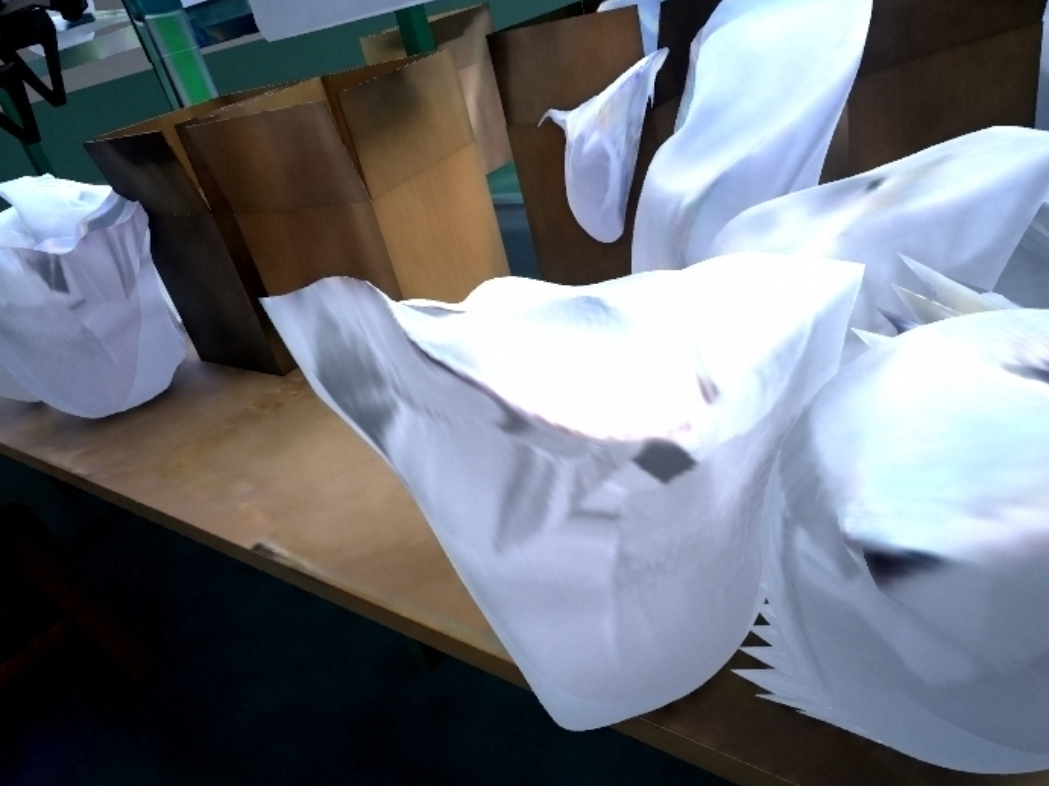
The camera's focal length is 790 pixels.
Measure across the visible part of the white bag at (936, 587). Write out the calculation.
Physical size ≈ 19.9 cm
Opposite edges: (904, 754), (994, 293)
Size in the image = √((994 − 904)² + (754 − 293)²) = 470 px
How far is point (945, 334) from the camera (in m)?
0.28
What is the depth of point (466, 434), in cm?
33.9
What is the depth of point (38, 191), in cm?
107.6
